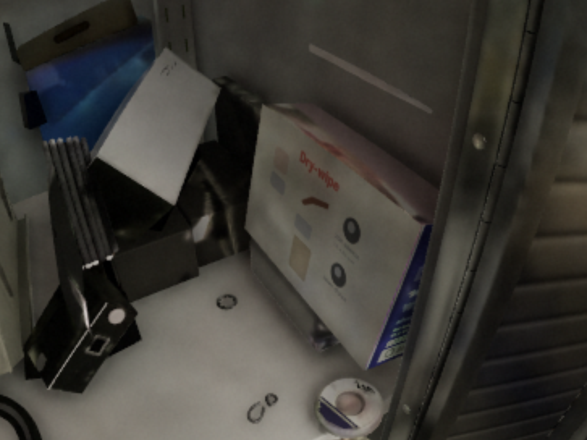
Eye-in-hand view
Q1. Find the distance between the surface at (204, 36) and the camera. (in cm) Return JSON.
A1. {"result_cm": 49.5}

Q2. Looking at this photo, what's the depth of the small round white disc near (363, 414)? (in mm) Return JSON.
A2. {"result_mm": 274}

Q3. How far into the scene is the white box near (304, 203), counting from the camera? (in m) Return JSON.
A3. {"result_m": 0.290}

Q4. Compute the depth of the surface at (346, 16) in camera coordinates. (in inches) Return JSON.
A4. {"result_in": 11.1}

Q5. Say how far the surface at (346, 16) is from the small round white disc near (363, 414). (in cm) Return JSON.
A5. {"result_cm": 24.5}

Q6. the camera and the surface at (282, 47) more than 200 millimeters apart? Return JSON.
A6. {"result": true}

